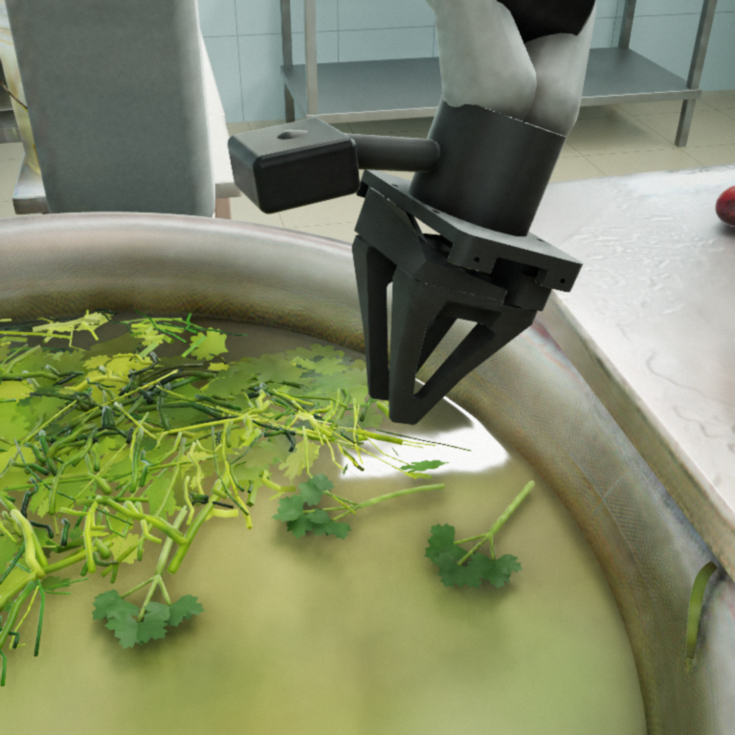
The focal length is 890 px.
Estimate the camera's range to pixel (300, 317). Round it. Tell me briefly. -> Close to 61 cm.
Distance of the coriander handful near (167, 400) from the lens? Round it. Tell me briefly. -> 54 cm, roughly.
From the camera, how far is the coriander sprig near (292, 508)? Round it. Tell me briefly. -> Roughly 46 cm.
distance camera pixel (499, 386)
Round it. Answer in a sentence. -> It's roughly 53 cm from the lens.
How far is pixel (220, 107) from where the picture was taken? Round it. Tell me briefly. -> Looks like 147 cm.
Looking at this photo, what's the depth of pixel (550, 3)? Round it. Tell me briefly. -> About 37 cm.
